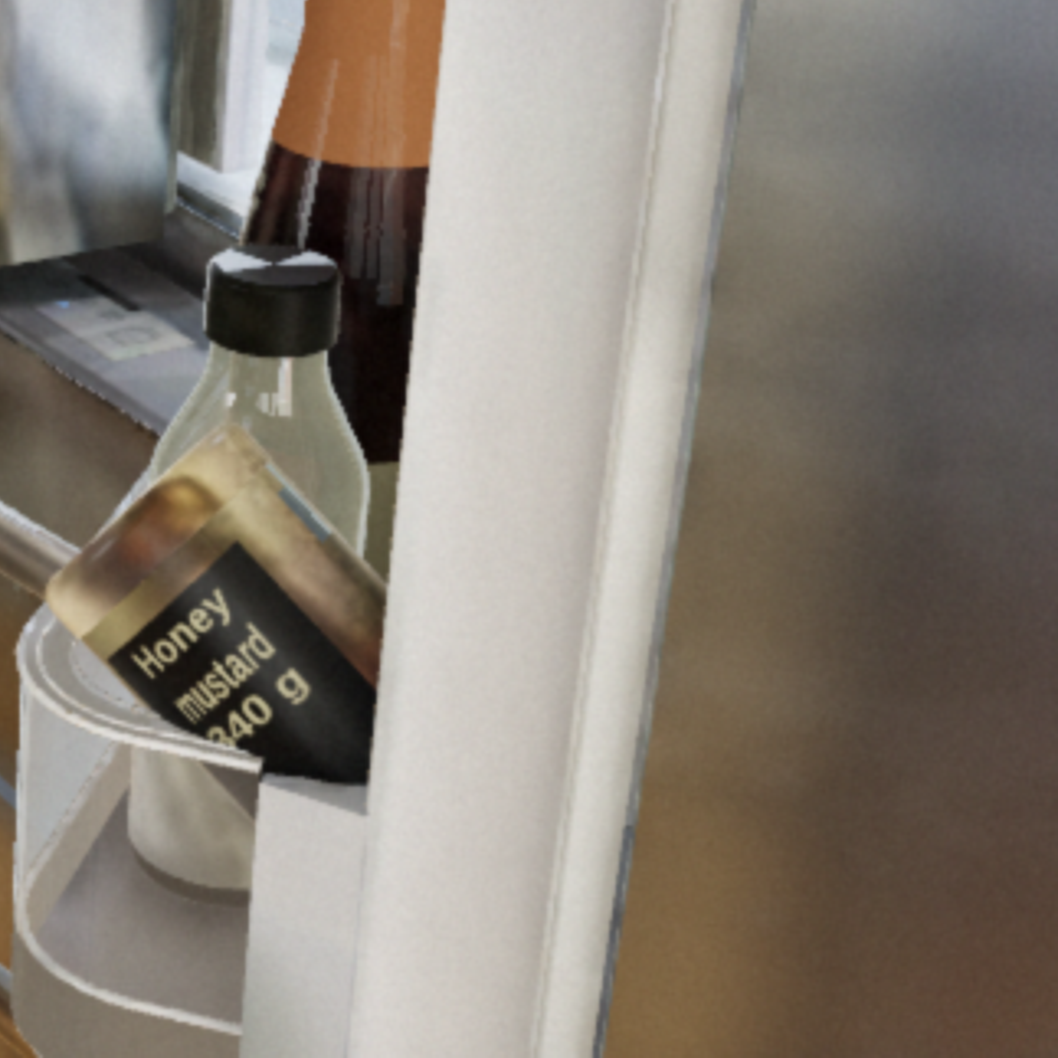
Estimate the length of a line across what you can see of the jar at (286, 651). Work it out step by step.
Physical size ≈ 5.0 cm
Edge pixels: (197, 735), (372, 572)
Size in the image = √((372 − 197)² + (735 − 572)²) = 239 px
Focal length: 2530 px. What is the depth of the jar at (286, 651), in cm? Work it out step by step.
Depth = focal length × physical size ÷ size in the image = 2530 × 5.0 ÷ 239 = 52.9 cm
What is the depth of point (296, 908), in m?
0.519
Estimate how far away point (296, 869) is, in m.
0.516
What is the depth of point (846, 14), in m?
0.381
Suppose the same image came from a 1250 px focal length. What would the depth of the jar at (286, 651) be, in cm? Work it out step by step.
Depth = focal length × physical size ÷ size in the image = 1250 × 5.0 ÷ 239 = 26.2 cm
